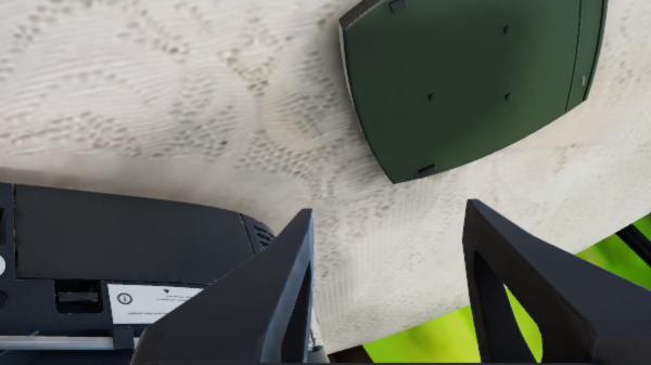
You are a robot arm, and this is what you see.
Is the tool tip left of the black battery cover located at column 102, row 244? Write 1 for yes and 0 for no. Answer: 0
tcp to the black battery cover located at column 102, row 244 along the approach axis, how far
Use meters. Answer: 0.079 metres
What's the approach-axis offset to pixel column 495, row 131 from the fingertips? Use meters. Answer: 0.187 metres
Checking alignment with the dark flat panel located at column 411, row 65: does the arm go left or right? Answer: right
